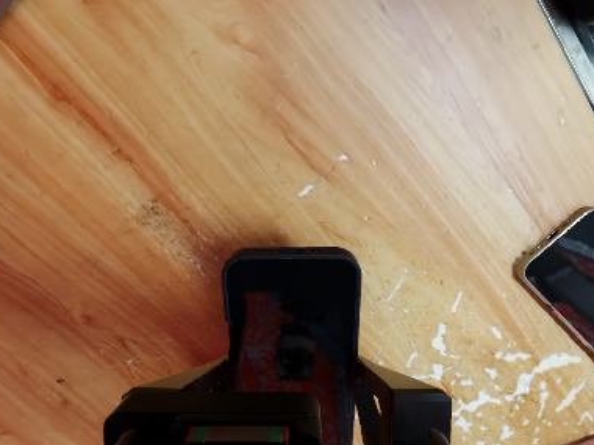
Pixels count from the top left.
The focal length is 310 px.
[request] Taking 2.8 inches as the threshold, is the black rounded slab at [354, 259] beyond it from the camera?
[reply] Yep.
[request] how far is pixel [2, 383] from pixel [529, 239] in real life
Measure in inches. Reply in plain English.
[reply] 16.5 inches or so.
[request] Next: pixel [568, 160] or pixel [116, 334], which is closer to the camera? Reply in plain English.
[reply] Pixel [568, 160] is nearer the lens.
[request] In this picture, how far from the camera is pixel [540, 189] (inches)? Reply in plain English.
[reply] It's roughly 8.3 inches from the lens.
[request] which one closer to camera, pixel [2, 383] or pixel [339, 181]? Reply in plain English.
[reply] Pixel [339, 181] is in front.
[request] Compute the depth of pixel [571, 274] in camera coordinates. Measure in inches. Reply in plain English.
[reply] Looks like 8.8 inches.
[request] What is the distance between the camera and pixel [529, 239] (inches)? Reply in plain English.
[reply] 8.8 inches, roughly.
